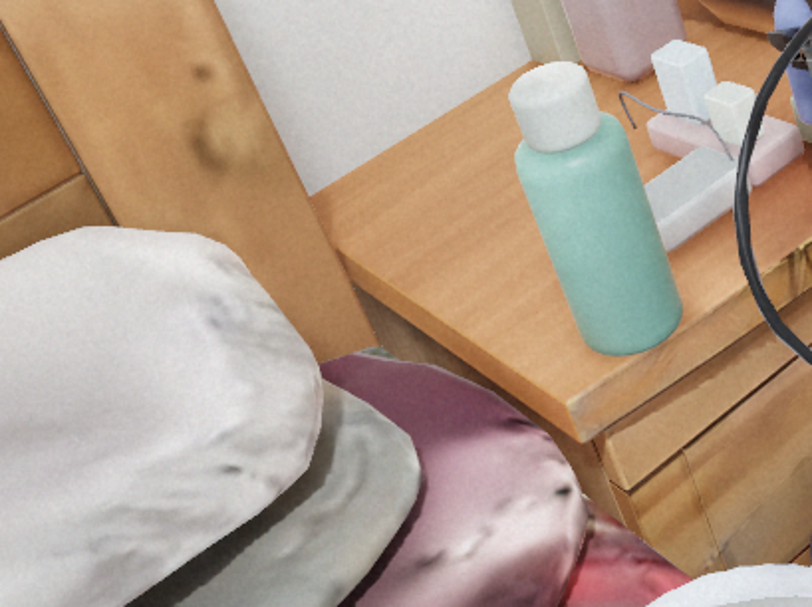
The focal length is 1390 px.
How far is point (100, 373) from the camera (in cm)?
72.1
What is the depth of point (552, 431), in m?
0.883
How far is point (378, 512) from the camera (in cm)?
72.4
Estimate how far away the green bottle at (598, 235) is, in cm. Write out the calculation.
Physical size: about 17.4 cm
Opposite edges: (542, 65), (638, 352)
Apparent size = sqrt((638 - 542)^2 + (352 - 65)^2) = 303 px
Depth = focal length * physical size / apparent size = 1390 * 17.4 / 303 = 79.8 cm
